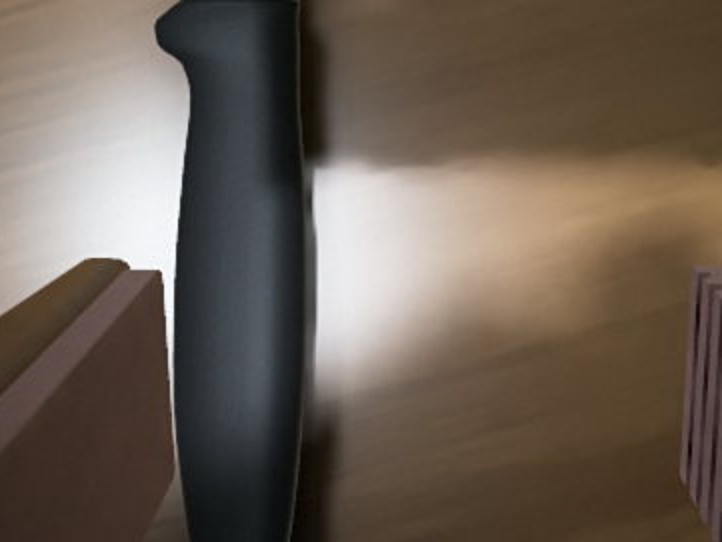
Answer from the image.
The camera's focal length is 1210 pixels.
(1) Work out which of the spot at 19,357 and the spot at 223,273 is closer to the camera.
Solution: The spot at 19,357
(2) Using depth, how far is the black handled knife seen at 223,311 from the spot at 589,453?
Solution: 7.4 cm
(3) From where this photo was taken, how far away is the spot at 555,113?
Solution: 21.6 cm
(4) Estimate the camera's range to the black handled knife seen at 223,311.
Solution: 21.2 cm
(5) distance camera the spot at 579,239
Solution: 21.9 cm
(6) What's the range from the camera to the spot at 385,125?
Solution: 21.7 cm
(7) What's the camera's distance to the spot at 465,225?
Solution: 22.0 cm
